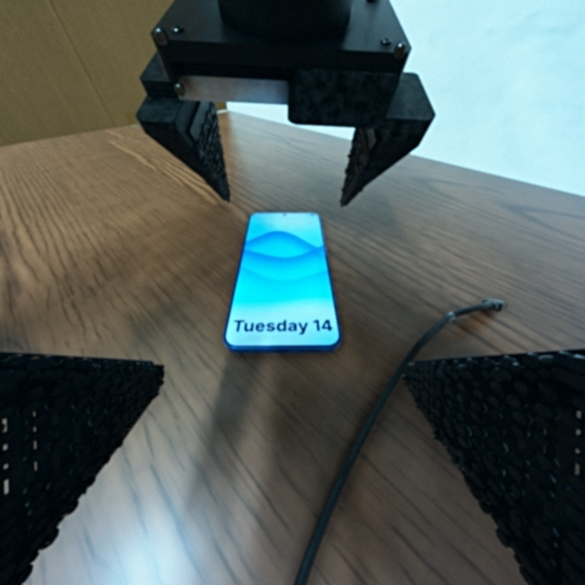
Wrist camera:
The black charging cable located at (377, 408) is how far from the spot at pixel (580, 105)?
a: 442 mm
b: 225 mm
a

The spot at pixel (411, 375) is how far from the spot at pixel (189, 193)?
a: 1425 mm
b: 518 mm
c: 859 mm
d: 312 mm
d

The spot at pixel (539, 156) is how far from the phone located at (282, 264)?
a: 748 mm
b: 407 mm
c: 1374 mm
b

The spot at pixel (73, 579) is how far from the spot at pixel (253, 180)?
a: 573 mm
b: 1499 mm
c: 927 mm
d: 354 mm
d

